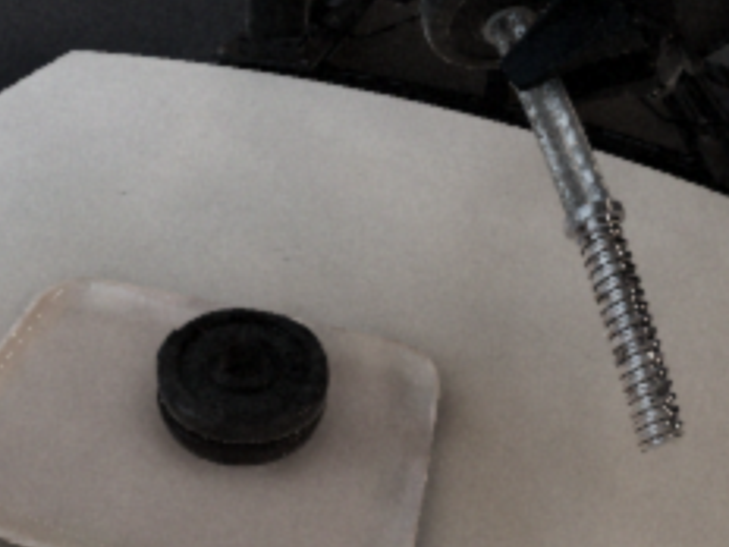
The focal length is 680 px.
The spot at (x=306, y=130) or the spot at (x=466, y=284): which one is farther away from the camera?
spot at (x=306, y=130)
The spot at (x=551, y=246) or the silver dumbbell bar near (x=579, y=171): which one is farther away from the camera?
spot at (x=551, y=246)
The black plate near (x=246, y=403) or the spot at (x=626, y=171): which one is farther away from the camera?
spot at (x=626, y=171)
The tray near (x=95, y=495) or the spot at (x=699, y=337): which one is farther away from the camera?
spot at (x=699, y=337)
